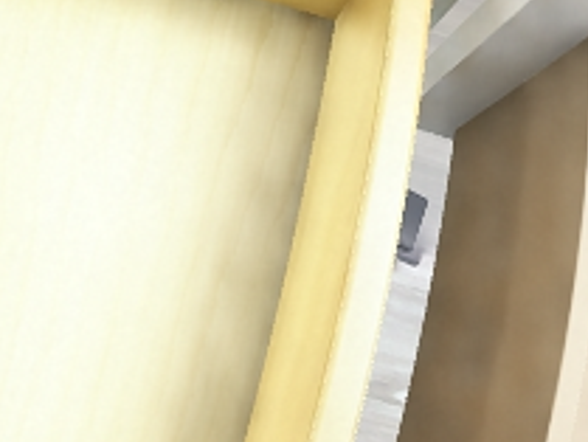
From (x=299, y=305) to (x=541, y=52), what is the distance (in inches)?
5.01

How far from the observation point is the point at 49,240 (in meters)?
0.24

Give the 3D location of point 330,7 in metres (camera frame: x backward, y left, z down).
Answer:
(-0.279, -0.016, -0.083)

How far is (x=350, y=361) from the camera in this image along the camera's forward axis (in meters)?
0.18

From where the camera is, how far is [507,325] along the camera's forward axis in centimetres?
24.3

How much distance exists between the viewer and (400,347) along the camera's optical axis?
3.519ft

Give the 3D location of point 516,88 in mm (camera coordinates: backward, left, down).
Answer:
(-281, -90, -52)

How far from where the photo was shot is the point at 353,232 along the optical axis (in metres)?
0.19

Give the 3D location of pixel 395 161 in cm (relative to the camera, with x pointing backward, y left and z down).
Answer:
(-19.7, -2.8, -1.6)

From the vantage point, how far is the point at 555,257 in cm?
22.5

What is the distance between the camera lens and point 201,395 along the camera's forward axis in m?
0.25

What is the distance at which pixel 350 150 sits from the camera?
21.8 cm

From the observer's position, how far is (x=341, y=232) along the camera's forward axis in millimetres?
204

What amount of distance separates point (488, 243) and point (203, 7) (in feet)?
0.47
